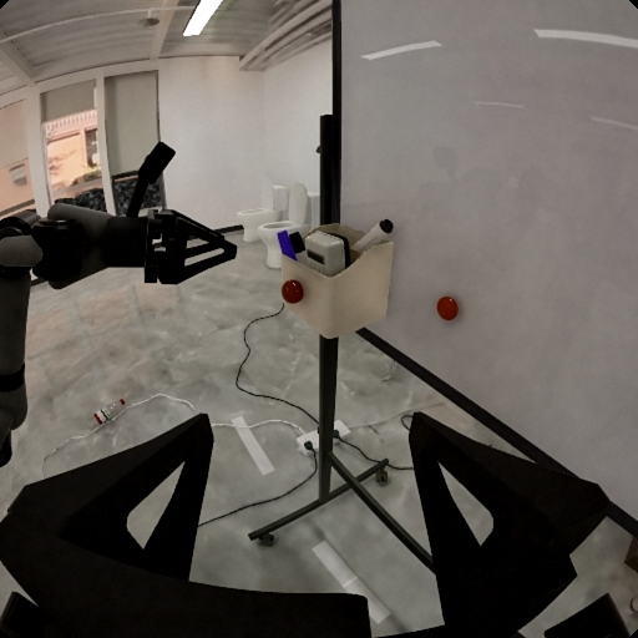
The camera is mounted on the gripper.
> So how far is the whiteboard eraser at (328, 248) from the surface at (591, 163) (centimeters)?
They're about 26.5 cm apart.
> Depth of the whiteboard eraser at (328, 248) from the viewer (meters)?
0.317 m.
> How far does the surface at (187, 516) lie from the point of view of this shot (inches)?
The surface at (187, 516) sits about 3.1 in away.
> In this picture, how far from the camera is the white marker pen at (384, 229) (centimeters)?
It's roughly 32.1 cm from the lens.
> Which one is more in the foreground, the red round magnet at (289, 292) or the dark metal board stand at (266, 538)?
the red round magnet
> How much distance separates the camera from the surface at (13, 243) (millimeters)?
Roughly 173 mm from the viewpoint.
